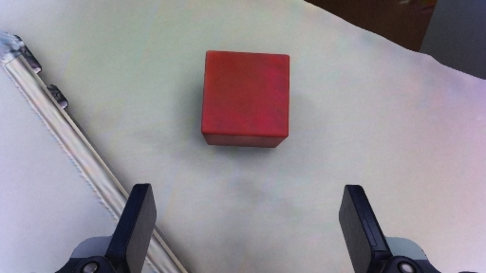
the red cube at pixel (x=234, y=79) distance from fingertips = 6.2 cm
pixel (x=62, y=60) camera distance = 23.6 cm
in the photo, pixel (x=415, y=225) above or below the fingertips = Below
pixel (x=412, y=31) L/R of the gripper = Right
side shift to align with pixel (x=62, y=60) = 13.4 cm left
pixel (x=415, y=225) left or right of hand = Right
